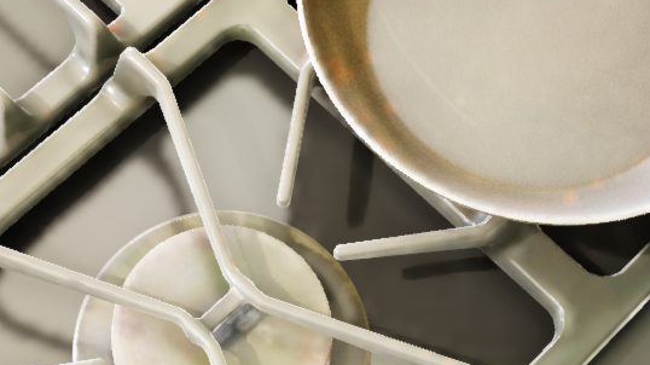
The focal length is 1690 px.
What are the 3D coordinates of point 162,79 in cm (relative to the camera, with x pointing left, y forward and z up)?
(6.7, 69.1, 4.2)

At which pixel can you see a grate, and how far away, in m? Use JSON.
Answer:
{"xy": [518, 251], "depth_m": 0.699}

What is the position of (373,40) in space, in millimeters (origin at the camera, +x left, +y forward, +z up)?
(-20, 698, 59)

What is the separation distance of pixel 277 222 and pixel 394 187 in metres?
0.05

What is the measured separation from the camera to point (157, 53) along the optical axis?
0.73 meters

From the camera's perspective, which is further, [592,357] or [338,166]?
[338,166]

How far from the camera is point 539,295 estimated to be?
2.291ft

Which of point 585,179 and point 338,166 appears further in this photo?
point 338,166

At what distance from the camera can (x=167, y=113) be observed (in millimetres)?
687

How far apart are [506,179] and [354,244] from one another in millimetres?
67

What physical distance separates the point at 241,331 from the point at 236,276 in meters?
0.03

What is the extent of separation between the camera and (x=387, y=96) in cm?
68.8

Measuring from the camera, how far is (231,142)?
0.74 m

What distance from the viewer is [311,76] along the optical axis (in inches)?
27.41

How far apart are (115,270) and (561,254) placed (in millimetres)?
187

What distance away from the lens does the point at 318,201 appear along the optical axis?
2.402ft

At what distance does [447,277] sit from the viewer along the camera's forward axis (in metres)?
0.72

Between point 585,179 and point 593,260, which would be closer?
point 585,179
